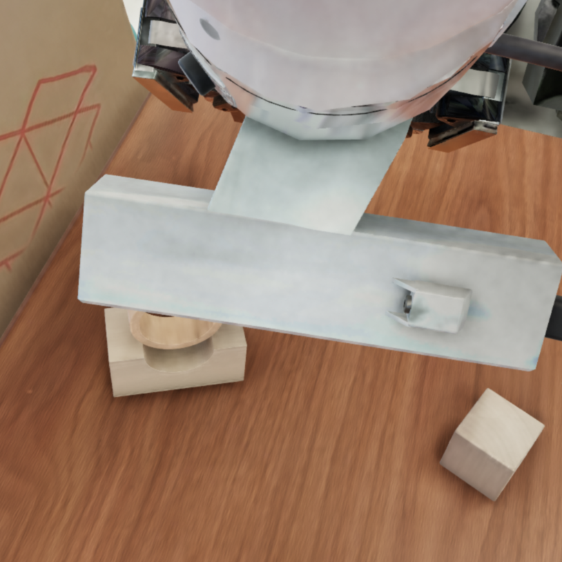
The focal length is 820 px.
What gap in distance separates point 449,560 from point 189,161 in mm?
261

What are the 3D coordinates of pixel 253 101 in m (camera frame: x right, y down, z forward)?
(-0.007, -0.045, 0.204)

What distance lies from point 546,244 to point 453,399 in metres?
0.161

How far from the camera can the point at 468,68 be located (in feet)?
0.660

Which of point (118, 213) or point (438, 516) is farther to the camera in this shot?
point (438, 516)

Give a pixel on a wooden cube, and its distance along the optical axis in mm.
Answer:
(487, 443), 342 mm

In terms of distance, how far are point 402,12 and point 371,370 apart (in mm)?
289

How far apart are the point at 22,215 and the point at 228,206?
0.229 m

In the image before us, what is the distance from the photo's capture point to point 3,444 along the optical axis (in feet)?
1.165

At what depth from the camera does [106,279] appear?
0.236 metres

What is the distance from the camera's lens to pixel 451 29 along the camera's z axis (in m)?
0.136

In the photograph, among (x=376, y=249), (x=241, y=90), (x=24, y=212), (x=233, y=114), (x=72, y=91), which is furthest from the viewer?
(x=72, y=91)

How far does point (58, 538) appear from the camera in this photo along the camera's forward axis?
33.2cm

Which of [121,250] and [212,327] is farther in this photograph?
[212,327]

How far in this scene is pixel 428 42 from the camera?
140 mm

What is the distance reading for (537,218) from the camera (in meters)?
0.472

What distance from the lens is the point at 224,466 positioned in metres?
0.358

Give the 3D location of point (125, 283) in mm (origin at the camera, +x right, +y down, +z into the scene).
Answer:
(-45, 1, 236)
